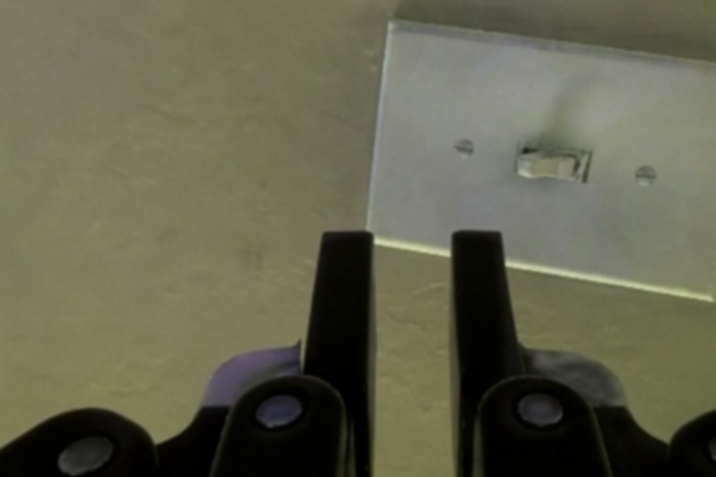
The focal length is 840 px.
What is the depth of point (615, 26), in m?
0.27
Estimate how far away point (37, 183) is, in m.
0.33
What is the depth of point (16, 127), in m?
0.32
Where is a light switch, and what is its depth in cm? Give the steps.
Pixel: (640, 124)
Edges: (547, 272), (580, 42)
Span in pixels = sqrt((580 - 547)**2 + (272 - 42)**2) = 232 px
Real span ~ 7.9 cm
Distance = focal length * real span / span in pixels = 840 * 7.9 / 232 = 28.6 cm
